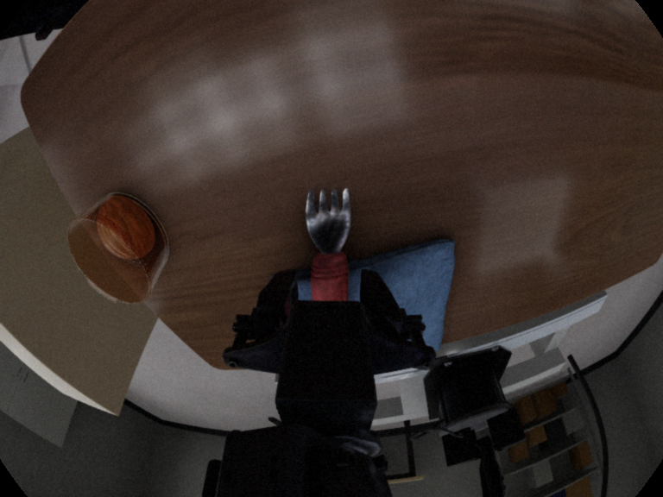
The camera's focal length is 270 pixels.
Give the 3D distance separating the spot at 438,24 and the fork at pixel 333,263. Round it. Around 16 cm.
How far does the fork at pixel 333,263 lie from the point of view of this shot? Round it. Around 17 cm.
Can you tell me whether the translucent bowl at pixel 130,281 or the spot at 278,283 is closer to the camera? The spot at 278,283.
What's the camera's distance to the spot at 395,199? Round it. Around 17 cm.
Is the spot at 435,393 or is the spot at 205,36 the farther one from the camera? The spot at 435,393.
